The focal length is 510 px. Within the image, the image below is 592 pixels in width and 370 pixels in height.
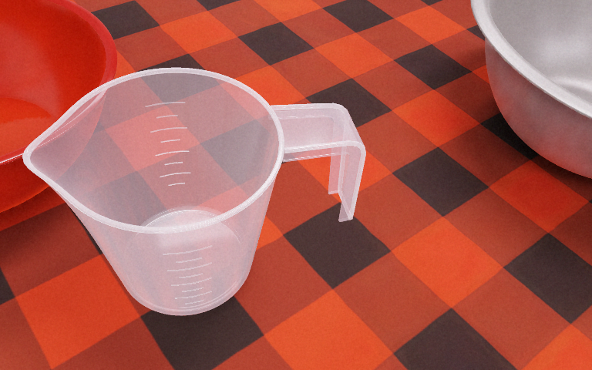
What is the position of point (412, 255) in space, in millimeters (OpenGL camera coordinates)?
(61, -37, -267)

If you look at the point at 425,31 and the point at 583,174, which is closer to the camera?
the point at 583,174

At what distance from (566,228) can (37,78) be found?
12.86 inches

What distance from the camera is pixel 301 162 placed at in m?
0.302

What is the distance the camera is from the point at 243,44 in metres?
0.372

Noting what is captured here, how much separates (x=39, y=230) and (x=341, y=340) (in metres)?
0.160

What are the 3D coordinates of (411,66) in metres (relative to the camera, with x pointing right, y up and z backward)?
(0.084, 0.086, -0.371)

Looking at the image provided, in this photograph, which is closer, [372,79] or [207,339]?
[207,339]

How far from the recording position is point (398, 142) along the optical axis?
320 millimetres

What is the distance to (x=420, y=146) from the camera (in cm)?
31.9

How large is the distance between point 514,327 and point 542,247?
55 mm

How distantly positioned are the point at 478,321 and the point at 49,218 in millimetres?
221

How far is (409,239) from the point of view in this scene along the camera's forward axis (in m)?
0.273

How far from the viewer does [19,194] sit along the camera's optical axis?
23.9 cm

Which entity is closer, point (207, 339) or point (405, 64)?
point (207, 339)

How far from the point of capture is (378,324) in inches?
9.46

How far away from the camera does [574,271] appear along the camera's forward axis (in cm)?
26.9
